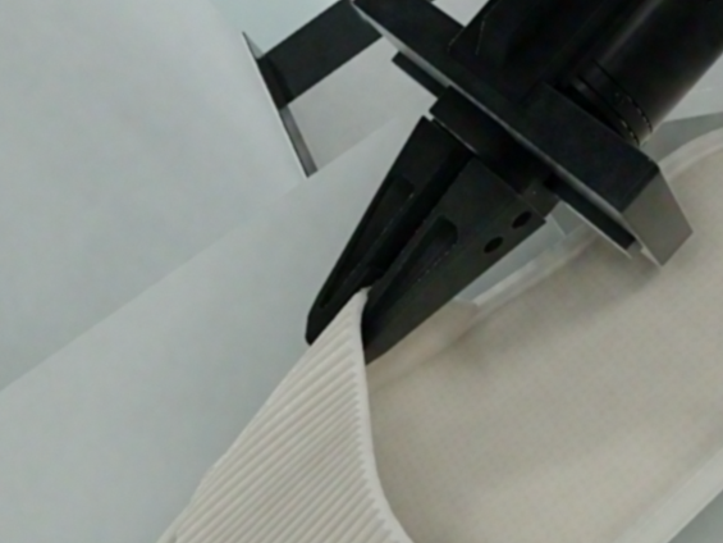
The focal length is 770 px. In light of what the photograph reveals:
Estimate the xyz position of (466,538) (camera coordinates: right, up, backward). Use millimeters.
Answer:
(26, -65, -198)

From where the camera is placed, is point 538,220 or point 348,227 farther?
point 348,227

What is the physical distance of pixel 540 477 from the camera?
197 millimetres

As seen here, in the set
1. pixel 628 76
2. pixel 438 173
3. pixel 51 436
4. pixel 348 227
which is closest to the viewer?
pixel 628 76

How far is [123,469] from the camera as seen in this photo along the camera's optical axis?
0.313 m

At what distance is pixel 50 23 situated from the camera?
86.4cm

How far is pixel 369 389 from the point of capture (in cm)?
23.5

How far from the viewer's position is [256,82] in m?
1.639

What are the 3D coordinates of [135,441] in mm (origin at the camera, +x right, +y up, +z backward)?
(-86, -64, -316)

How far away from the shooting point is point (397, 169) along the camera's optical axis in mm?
209

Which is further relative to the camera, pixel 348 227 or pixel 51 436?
pixel 51 436

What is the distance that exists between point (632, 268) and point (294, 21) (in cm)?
177.4

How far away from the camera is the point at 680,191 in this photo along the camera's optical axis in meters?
0.214

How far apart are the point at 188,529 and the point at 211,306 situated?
130 mm

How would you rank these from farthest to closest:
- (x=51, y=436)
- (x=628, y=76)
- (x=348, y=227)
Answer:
1. (x=51, y=436)
2. (x=348, y=227)
3. (x=628, y=76)

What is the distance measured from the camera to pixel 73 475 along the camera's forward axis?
324 mm

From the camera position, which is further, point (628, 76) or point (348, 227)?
point (348, 227)

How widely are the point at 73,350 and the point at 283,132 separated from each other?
4.151 feet

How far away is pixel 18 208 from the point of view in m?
0.609

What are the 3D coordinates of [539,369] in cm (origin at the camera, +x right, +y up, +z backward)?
(4.9, -2.6, -21.2)

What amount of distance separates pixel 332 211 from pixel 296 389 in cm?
12.7

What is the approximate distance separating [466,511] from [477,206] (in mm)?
77

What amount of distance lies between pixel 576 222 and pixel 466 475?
0.584 ft
